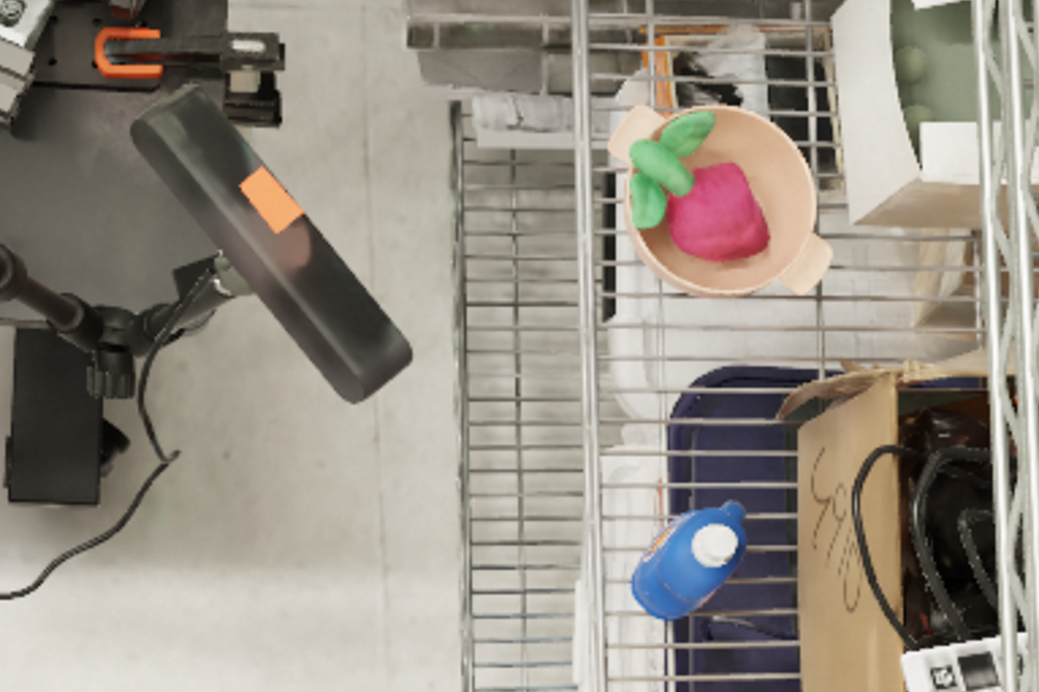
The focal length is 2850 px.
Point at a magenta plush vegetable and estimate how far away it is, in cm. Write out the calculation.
Location: (720, 207)
Edge pixels: (659, 140), (720, 262)
Size in the image = sqrt((720 - 659)**2 + (262 - 140)**2) = 136 px
True size ~ 8.8 cm
Depth = focal length * true size / size in the image = 2850 * 8.8 / 136 = 184.4 cm
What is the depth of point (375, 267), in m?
2.50
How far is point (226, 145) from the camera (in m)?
1.38
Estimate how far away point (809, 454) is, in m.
1.75
